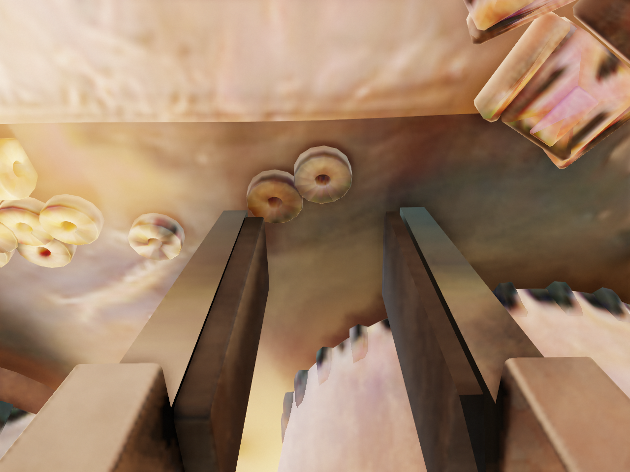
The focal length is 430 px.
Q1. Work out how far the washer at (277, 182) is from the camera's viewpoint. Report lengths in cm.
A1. 7.0

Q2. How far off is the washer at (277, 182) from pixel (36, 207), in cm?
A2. 4.1

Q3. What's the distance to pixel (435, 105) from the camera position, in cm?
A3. 5.8

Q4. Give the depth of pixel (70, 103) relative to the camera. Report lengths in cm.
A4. 5.7

